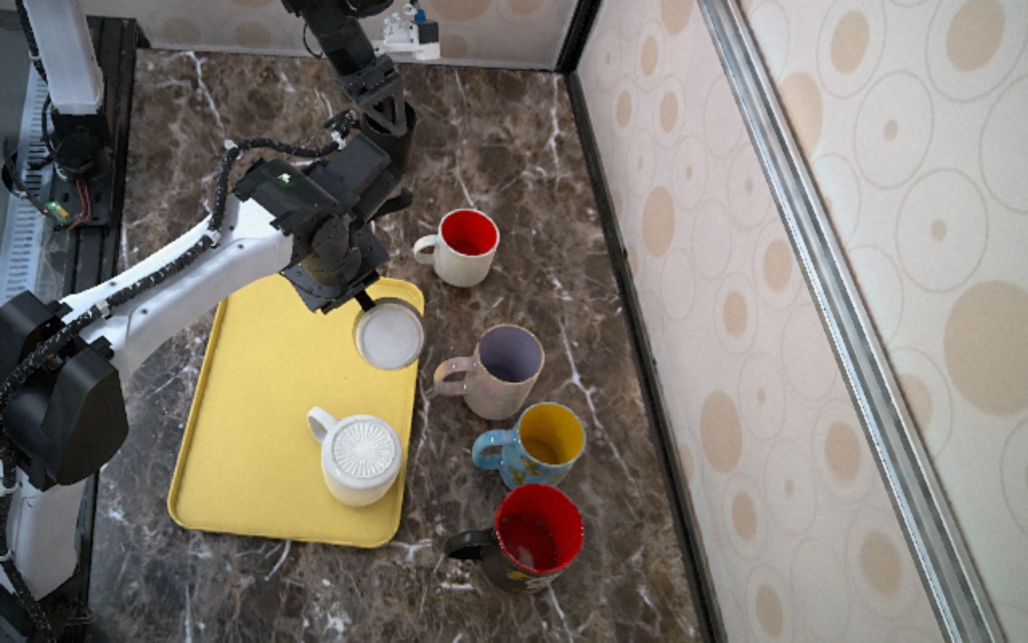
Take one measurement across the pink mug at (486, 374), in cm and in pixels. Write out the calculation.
True size ≈ 12.7 cm
Edge pixels: (469, 405), (514, 324)
Apparent size = √((514 - 469)² + (405 - 324)²) = 93 px
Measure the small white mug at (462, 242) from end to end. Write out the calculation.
True size ≈ 11.1 cm
Edge pixels: (438, 276), (484, 213)
Apparent size = √((484 - 438)² + (276 - 213)²) = 78 px
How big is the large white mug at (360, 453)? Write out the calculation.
True size ≈ 10.5 cm
Edge pixels: (350, 416), (374, 501)
Apparent size = √((374 - 350)² + (501 - 416)²) = 88 px
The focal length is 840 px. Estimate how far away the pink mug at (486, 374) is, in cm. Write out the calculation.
Depth = focal length × true size / apparent size = 840 × 12.7 / 93 = 114.7 cm
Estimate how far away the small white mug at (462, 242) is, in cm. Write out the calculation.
Depth = focal length × true size / apparent size = 840 × 11.1 / 78 = 119.5 cm
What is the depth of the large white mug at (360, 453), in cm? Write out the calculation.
Depth = focal length × true size / apparent size = 840 × 10.5 / 88 = 100.2 cm
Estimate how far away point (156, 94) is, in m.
1.275
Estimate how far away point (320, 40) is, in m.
1.019
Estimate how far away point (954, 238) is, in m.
0.694
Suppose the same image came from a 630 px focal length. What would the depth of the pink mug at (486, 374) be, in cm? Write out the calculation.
Depth = focal length × true size / apparent size = 630 × 12.7 / 93 = 86.0 cm
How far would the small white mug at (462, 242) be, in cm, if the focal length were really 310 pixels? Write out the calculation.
Depth = focal length × true size / apparent size = 310 × 11.1 / 78 = 44.1 cm
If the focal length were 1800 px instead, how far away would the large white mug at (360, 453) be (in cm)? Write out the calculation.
Depth = focal length × true size / apparent size = 1800 × 10.5 / 88 = 214.8 cm
